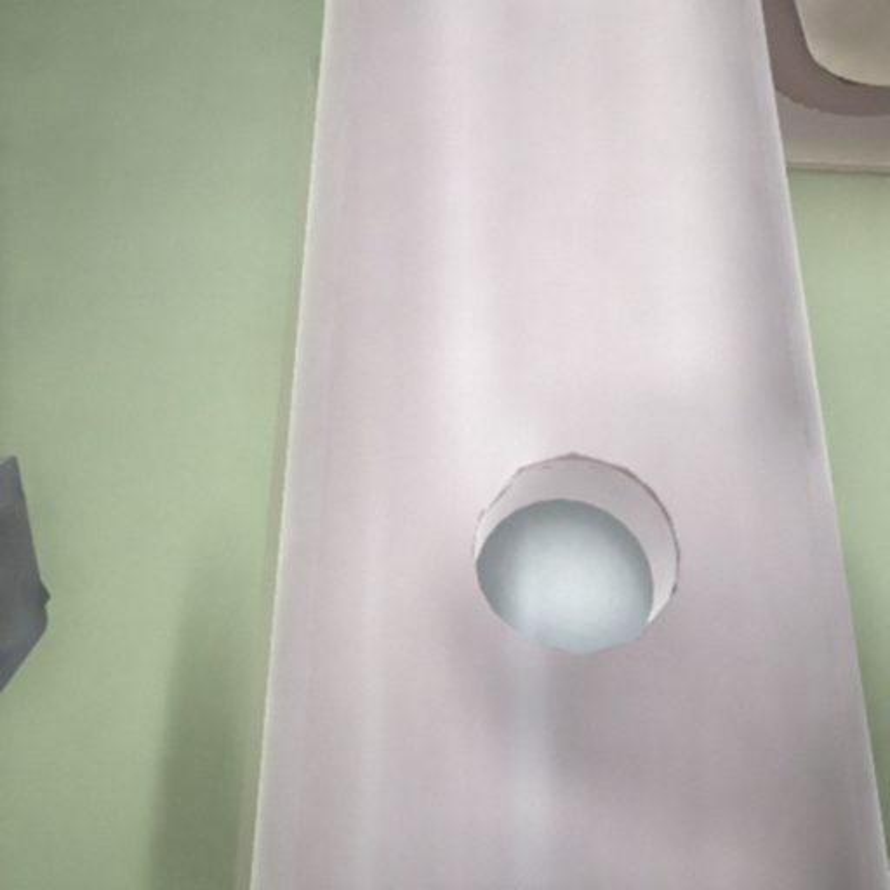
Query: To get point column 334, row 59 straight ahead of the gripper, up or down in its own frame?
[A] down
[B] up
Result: [B] up
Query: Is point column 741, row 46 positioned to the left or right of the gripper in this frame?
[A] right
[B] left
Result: [A] right
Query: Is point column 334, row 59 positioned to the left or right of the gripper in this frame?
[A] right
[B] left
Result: [B] left
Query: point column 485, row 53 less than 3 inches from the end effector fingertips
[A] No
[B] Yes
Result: [B] Yes
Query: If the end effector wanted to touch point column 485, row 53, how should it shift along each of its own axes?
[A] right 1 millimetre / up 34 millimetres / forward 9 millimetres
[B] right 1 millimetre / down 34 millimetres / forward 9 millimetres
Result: [A] right 1 millimetre / up 34 millimetres / forward 9 millimetres
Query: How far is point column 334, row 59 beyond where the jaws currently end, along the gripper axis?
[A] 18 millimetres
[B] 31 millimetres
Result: [A] 18 millimetres
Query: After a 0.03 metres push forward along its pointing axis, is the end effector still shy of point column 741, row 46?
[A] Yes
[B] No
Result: [B] No
